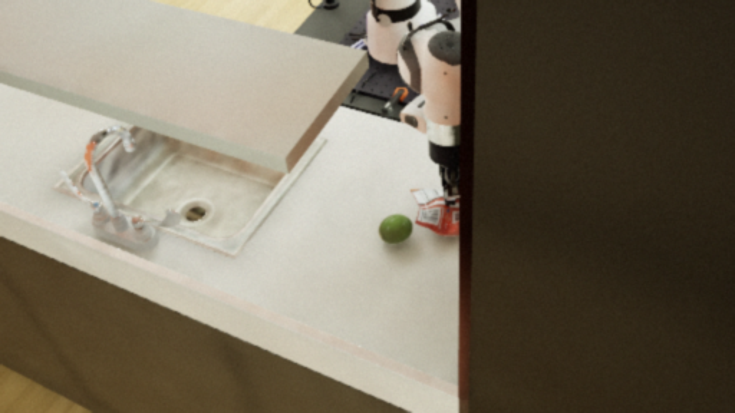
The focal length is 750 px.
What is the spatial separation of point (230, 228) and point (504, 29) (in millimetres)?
1134

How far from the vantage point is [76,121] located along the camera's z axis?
1.770 meters

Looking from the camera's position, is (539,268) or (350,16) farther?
(350,16)

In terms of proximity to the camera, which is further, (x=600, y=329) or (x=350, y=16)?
(x=350, y=16)

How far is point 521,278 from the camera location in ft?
2.690

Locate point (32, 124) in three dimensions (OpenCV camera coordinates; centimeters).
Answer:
(-79.0, -19.5, 177.7)

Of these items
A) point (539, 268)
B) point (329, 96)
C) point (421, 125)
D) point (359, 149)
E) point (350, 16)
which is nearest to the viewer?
point (539, 268)

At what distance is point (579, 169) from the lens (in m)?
0.673

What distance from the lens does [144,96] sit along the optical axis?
0.974 meters

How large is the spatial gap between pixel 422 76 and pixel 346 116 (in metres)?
0.495

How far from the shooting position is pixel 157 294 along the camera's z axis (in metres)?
1.352

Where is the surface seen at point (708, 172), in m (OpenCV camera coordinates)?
(0.276, -0.027, 0.610)

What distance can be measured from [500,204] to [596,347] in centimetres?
22.0

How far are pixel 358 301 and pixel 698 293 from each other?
71.7 centimetres

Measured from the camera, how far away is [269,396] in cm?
143.4

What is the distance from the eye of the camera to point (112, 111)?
980 mm

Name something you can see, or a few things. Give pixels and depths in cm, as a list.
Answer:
- faucet spout (92,149): 134.1 cm
- green lime (392,227): 138.6 cm
- faucet handle (172,218): 139.9 cm

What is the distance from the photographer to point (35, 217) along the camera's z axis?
1.413 metres
